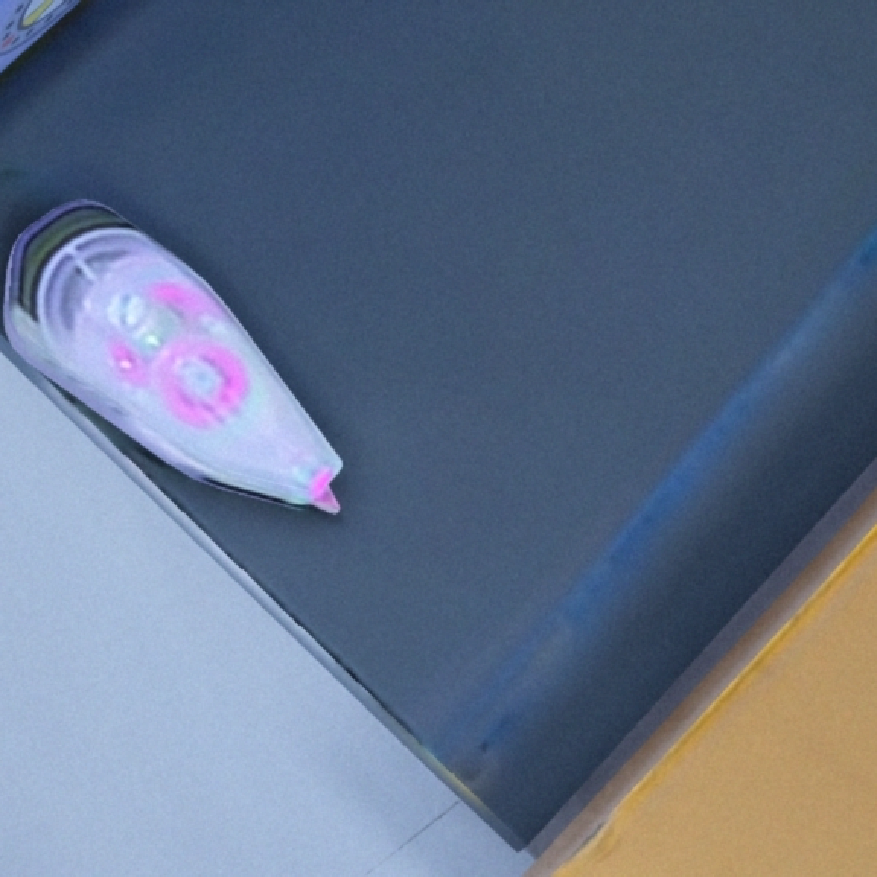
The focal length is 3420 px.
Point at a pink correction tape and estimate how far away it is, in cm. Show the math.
Location: (172, 385)
Edges: (13, 245), (334, 477)
Size in pixels = √((334 - 13)² + (477 - 245)²) = 396 px
Actual size ≈ 9.8 cm
Distance = focal length × actual size / size in pixels = 3420 × 9.8 / 396 = 84.6 cm
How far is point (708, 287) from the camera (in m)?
0.889
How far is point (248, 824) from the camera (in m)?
1.089
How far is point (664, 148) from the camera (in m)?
0.898
